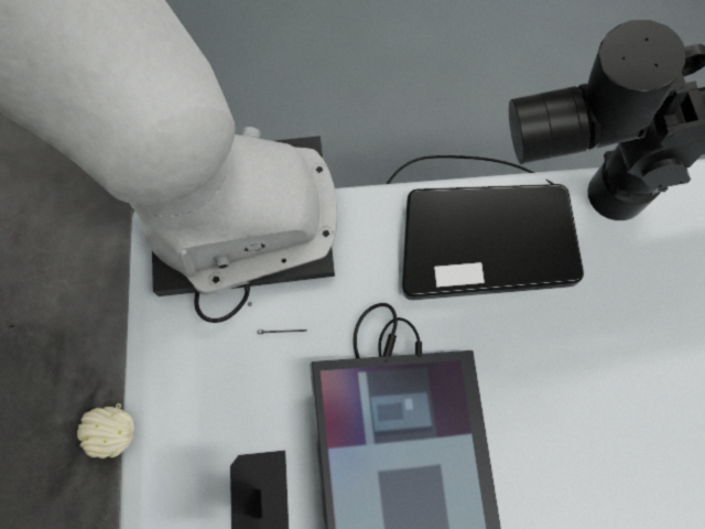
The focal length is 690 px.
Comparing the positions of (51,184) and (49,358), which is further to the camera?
(51,184)

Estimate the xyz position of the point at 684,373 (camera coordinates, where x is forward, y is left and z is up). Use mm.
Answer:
(730, -354, -116)

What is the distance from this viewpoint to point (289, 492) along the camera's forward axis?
719 millimetres

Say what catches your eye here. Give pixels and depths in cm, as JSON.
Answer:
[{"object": "white twisted bun", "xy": [94, 435], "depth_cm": 71.6}]

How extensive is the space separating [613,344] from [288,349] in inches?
13.96

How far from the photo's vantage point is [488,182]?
810 mm

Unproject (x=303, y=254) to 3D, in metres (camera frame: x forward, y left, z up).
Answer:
(0.774, 0.055, 0.012)

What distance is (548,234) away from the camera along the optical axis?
0.77 metres

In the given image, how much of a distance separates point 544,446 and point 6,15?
61.2 centimetres

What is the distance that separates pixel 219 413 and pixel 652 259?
0.51 metres

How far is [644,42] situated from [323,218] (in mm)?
388

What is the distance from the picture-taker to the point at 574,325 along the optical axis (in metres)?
0.75

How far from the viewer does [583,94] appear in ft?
1.93

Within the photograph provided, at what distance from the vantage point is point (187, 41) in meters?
0.45

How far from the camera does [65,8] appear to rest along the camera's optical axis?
1.220ft

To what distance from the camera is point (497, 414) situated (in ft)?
2.39

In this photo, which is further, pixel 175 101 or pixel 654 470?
pixel 654 470

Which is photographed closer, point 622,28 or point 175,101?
point 175,101
